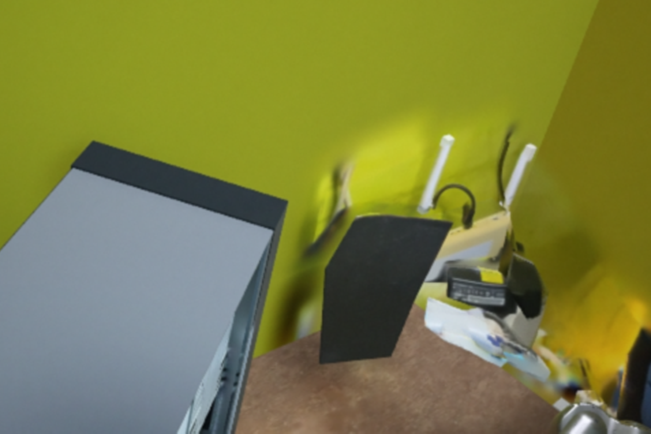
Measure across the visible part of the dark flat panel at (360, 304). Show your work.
True size: about 19.7 cm
Edges: (334, 362), (403, 215)
Apparent size = sqrt((403 - 334)^2 + (362 - 215)^2) = 162 px
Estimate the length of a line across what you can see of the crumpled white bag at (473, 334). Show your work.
True size: about 10.6 cm
Edges: (425, 311), (502, 348)
Apparent size = sqrt((502 - 425)^2 + (348 - 311)^2) = 85 px
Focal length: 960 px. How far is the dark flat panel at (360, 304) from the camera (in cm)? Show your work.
Depth = focal length * true size / apparent size = 960 * 19.7 / 162 = 116.7 cm
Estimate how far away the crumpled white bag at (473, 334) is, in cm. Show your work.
Depth = focal length * true size / apparent size = 960 * 10.6 / 85 = 119.7 cm
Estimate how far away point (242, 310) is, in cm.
80.5
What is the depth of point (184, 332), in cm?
64.5
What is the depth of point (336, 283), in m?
1.126
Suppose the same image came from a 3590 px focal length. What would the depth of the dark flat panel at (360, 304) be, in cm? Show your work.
Depth = focal length * true size / apparent size = 3590 * 19.7 / 162 = 436.6 cm
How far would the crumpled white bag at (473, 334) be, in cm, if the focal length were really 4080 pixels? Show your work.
Depth = focal length * true size / apparent size = 4080 * 10.6 / 85 = 508.8 cm
